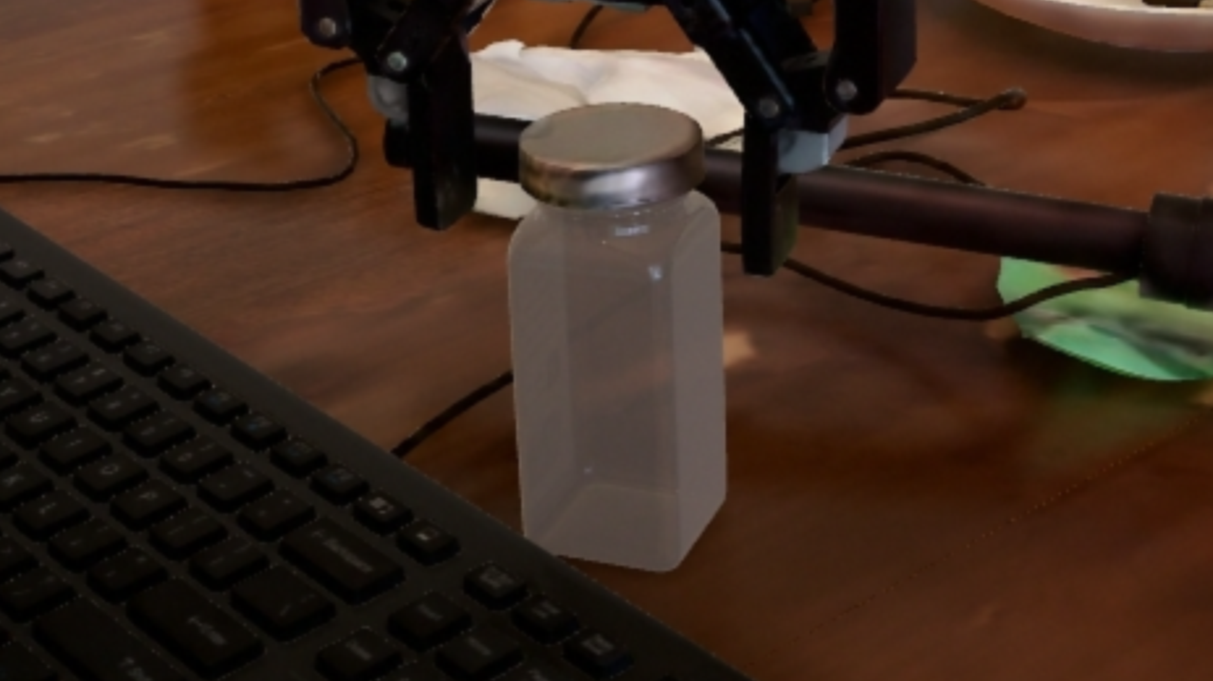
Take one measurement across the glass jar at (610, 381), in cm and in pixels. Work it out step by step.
Physical size ≈ 5.4 cm
Opposite edges: (513, 385), (722, 378)
Apparent size = √((722 − 513)² + (385 − 378)²) = 209 px
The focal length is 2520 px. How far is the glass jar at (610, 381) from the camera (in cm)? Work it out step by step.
Distance from the camera = focal length × physical size ÷ apparent size = 2520 × 5.4 ÷ 209 = 65.1 cm
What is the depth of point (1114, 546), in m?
0.638
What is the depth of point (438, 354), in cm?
73.9
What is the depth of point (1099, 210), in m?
0.711
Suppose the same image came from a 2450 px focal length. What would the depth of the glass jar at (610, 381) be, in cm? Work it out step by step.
Distance from the camera = focal length × physical size ÷ apparent size = 2450 × 5.4 ÷ 209 = 63.3 cm
